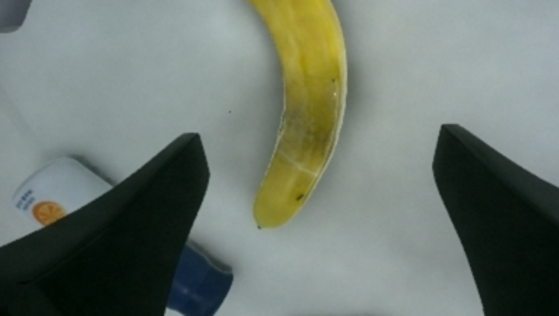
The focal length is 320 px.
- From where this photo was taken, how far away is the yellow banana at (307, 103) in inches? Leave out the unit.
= 6.1
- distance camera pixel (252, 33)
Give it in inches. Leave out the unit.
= 7.0
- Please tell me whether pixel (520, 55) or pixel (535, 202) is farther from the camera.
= pixel (520, 55)
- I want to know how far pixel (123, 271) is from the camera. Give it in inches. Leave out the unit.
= 3.3
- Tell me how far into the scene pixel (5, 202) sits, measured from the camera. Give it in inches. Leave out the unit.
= 14.8
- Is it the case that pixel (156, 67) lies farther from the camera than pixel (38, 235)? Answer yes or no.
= Yes.
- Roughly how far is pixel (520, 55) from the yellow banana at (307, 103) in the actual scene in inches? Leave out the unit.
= 4.2
